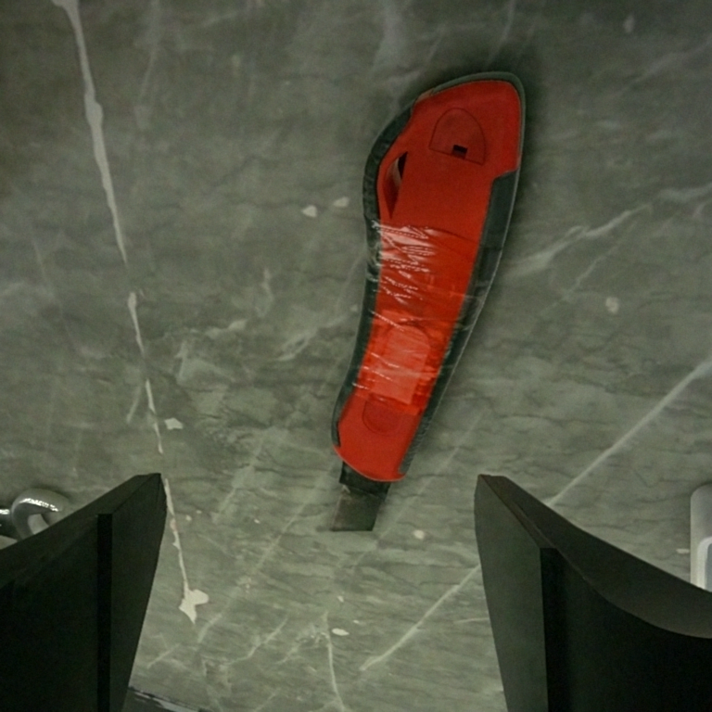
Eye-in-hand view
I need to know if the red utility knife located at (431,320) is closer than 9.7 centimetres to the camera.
no

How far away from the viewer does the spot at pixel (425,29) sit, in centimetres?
17.2

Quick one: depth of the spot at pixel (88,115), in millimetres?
213

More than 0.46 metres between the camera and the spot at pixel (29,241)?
no

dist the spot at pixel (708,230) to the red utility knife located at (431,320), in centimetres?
7.7

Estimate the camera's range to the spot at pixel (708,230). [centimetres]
18.2

